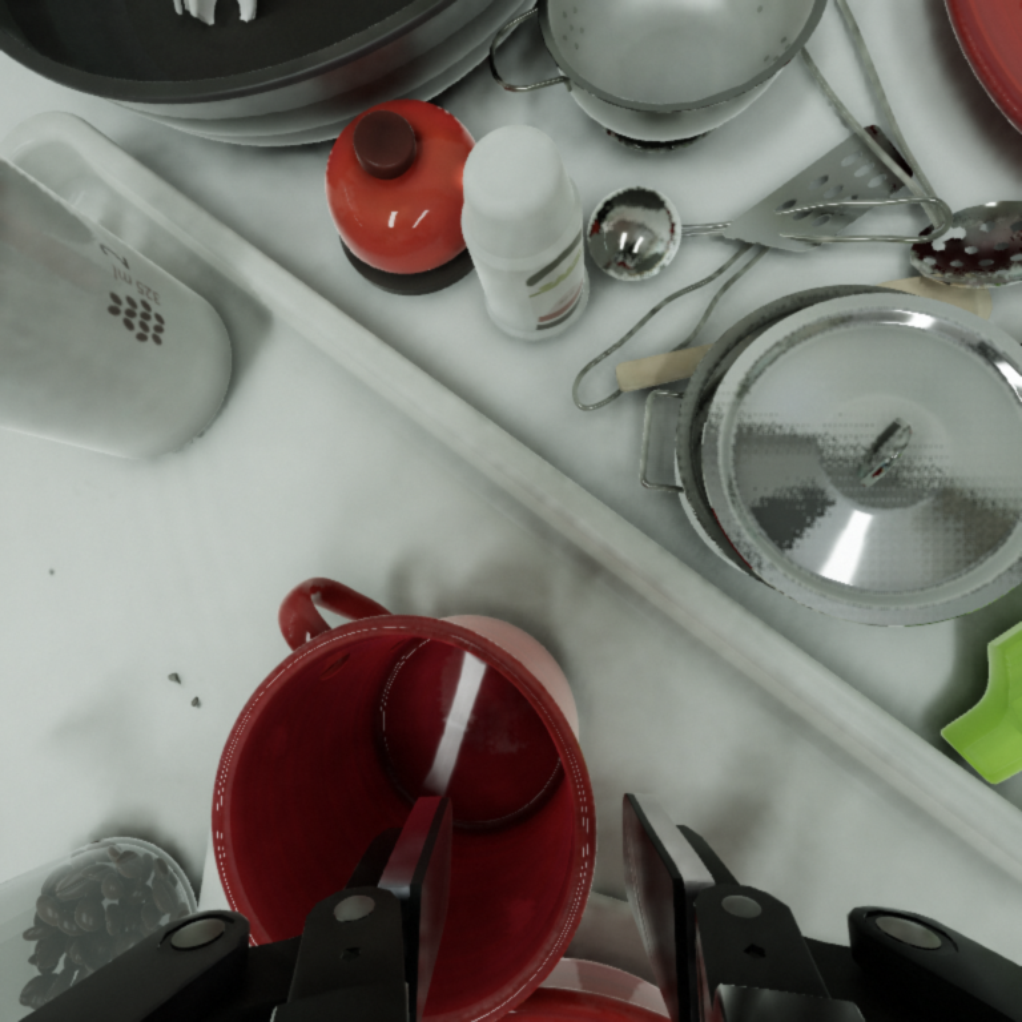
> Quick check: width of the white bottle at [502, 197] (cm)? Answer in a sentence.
It's about 3.8 cm across.
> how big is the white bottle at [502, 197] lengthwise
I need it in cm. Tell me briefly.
Probably 7.5 cm.
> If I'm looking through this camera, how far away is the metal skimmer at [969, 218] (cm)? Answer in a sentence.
That's 19.6 cm.
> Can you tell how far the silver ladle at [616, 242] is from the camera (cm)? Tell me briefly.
Somewhere near 19.8 cm.
